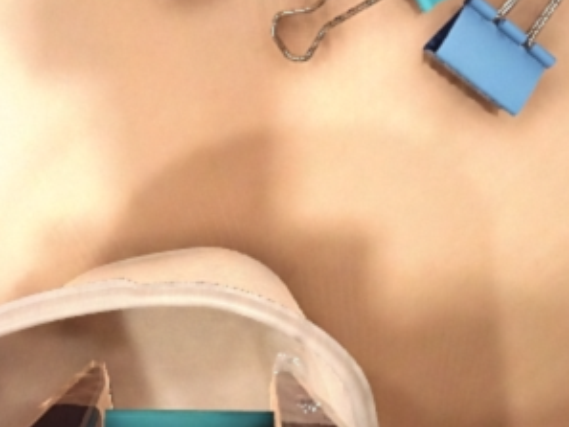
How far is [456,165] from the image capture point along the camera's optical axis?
0.542 feet

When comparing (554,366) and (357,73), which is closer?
(357,73)

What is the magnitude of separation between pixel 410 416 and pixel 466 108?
0.351 ft

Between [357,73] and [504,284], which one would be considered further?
[504,284]

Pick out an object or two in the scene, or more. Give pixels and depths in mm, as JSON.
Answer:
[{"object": "blue binder clip", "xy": [491, 73], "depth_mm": 145}]

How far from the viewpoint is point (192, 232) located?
173 millimetres

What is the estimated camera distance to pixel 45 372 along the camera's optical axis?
0.178 meters

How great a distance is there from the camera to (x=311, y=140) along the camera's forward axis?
16.2 centimetres

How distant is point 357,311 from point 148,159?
79 millimetres

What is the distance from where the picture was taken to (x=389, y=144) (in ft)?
0.533

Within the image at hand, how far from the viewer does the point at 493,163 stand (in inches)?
6.50

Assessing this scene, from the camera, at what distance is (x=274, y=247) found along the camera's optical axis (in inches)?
6.92

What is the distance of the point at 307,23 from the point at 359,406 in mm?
92

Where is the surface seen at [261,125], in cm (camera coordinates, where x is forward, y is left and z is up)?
(16.0, 0.7, 2.3)

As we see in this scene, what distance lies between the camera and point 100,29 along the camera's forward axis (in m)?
0.148

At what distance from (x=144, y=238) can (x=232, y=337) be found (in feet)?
0.141

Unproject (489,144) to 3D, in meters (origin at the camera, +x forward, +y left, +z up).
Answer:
(0.163, -0.053, 0.018)
